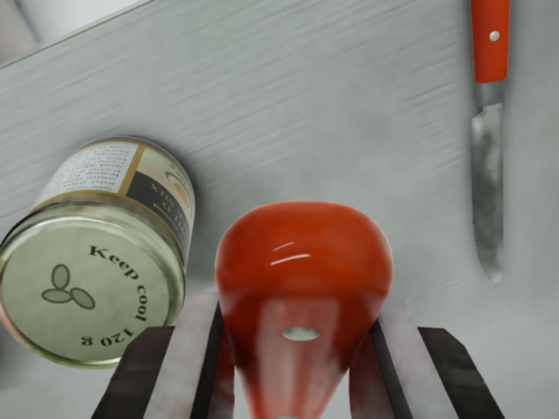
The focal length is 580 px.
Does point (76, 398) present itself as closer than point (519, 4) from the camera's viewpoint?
No

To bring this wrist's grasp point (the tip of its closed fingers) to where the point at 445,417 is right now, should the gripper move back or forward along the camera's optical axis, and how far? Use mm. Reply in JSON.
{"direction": "back", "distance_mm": 33}

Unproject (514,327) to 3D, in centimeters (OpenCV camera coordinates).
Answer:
(14.7, 7.4, 36.4)

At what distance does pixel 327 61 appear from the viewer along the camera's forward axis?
28.3cm

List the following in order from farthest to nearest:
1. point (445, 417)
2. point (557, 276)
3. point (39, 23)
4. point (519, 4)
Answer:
point (39, 23)
point (557, 276)
point (519, 4)
point (445, 417)

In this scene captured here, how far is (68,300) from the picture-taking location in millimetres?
226

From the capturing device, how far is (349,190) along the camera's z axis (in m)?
0.315

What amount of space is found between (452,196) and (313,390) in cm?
24.7

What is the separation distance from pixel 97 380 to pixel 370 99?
238 mm

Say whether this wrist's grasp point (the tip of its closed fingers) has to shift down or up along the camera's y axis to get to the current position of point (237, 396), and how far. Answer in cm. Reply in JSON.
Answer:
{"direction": "down", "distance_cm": 9.9}

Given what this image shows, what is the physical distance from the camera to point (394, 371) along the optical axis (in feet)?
0.212

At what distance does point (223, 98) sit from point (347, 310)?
9.34 inches

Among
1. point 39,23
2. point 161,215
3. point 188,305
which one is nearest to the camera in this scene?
point 188,305

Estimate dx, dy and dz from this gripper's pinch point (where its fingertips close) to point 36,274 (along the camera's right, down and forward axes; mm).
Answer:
(-95, 3, 129)

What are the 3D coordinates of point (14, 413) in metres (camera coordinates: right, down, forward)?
(-0.169, 0.130, 0.371)

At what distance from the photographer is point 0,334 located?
0.343 meters

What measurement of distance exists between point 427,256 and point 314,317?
0.937 feet

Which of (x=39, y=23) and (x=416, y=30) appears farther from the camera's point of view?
(x=39, y=23)

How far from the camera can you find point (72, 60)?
275 millimetres

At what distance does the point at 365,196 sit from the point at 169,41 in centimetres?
12.9

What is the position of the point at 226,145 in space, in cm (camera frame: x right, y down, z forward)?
(-2.7, -3.3, 29.9)

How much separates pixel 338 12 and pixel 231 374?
9.03 inches

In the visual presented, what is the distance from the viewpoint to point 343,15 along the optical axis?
273 millimetres

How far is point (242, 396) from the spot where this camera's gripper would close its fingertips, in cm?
30.3

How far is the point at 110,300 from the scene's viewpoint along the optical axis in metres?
0.228

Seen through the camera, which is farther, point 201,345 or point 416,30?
point 416,30

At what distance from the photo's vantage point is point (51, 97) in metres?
0.282
